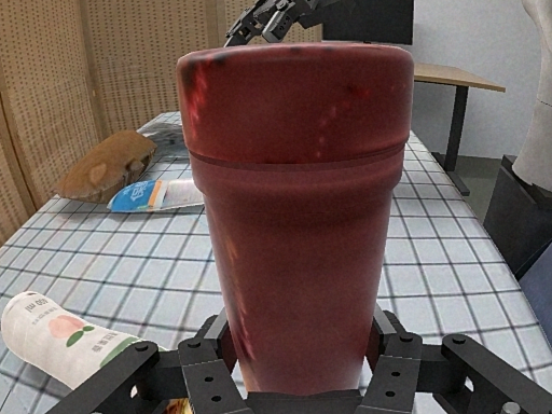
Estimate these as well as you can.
is pixel (165, 364) closer than 0.19 meters to the camera -> Yep.
Which of pixel (99, 334) or pixel (523, 243) is the shorter distance from the camera? -> pixel (99, 334)
For this image, determine the depth of pixel (341, 294). Measure in m. Just the number. -> 0.083
Which has the lower depth value, pixel (343, 326) or pixel (198, 135)? -> pixel (198, 135)
Check: pixel (380, 211) nearer than 0.034 meters to camera? -> Nope.
